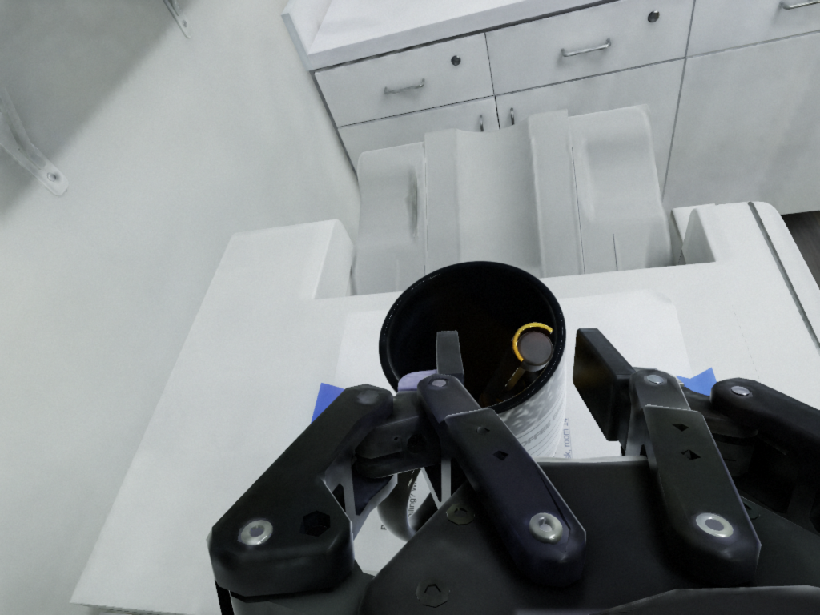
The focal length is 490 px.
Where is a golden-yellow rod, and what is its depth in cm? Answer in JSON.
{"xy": [516, 358], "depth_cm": 17.8}
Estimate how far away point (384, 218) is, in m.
0.608
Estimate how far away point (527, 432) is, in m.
0.223
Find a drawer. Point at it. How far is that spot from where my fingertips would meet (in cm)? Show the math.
Where the fingertips would meet: at (514, 354), depth ≈ 17.6 cm
Drawer: at (629, 34), depth ≈ 111.9 cm
Ahead = object depth − fingertip depth = 111.9 − 17.6 = 94.3 cm
Right of the fingertips ≈ 46.6 cm
Down from the fingertips ≈ -64.4 cm
Straight-line distance = √(ahead² + right² + down²) = √(94.3² + 46.6² + (-64.4)²) = 123.3 cm
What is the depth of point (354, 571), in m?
0.085
